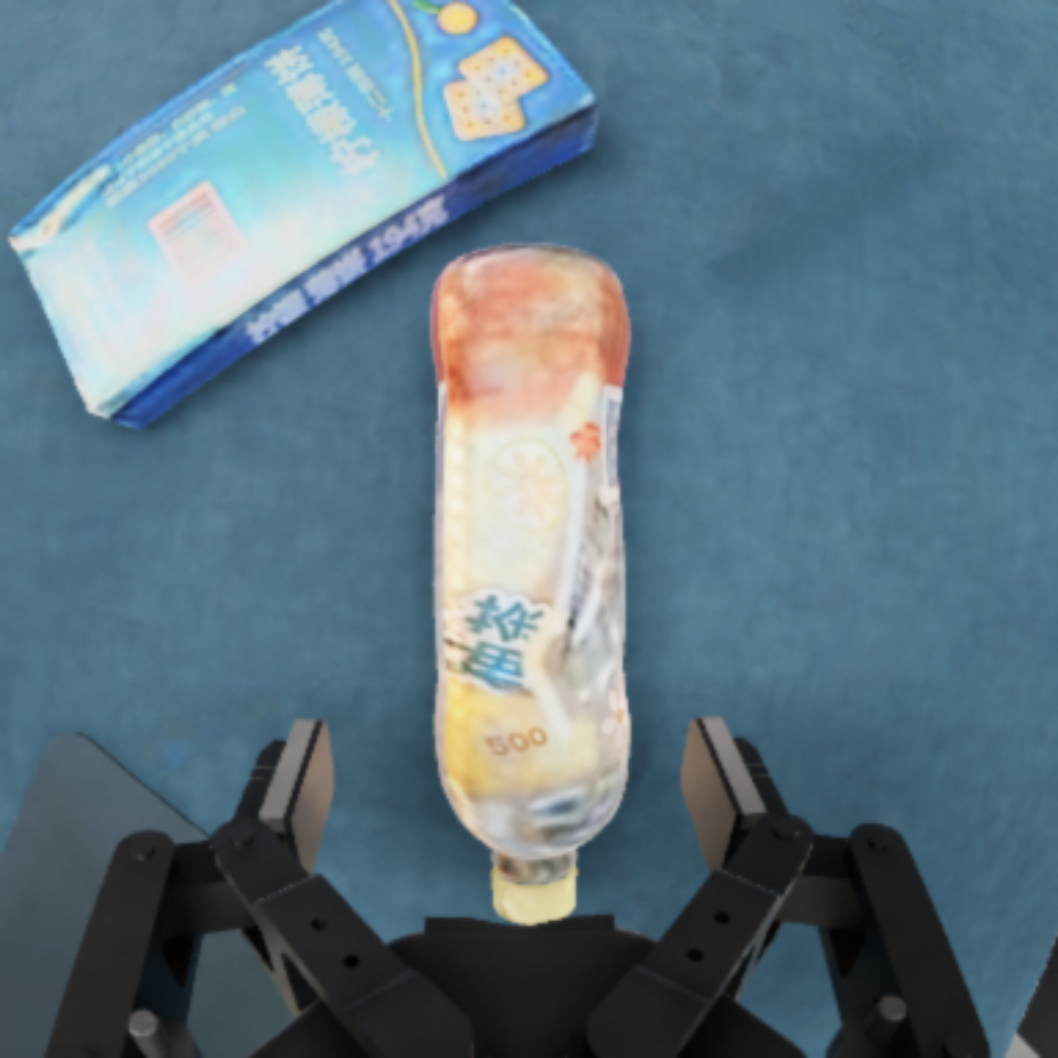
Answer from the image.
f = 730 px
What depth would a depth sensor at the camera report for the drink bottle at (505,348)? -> 20.5cm.
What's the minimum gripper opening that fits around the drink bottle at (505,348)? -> 5.8cm.
